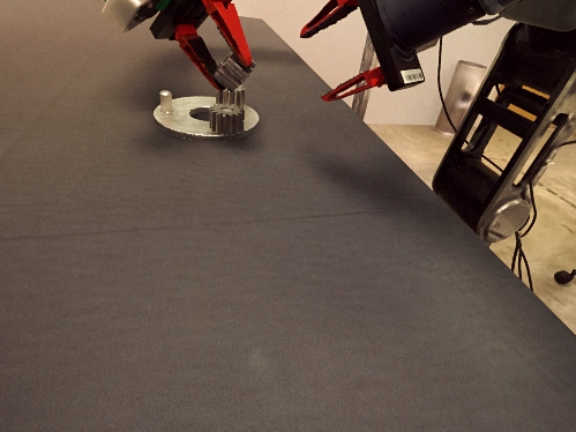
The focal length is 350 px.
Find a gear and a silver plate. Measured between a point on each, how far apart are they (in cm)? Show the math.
Gear: at (219, 118), depth: about 42.0 cm
Silver plate: at (167, 112), depth: about 46.0 cm
Gap in the image plane: about 8.2 cm
Depth gap = 46.0 - 42.0 = 4.0 cm
Total distance = sqrt(gap in the image plane^2 + depth gap^2) = sqrt(8.2^2 + 4.0^2) = 9.1 cm
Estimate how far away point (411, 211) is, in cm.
36.3
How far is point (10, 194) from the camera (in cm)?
29.3
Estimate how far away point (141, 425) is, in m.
0.17
